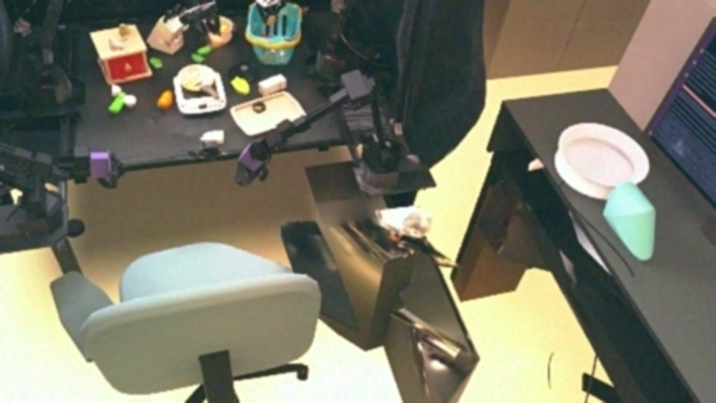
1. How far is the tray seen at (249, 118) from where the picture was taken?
About 2.02 m.
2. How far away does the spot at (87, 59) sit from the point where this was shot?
About 2.15 m.
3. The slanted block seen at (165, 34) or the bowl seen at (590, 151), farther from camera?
The slanted block.
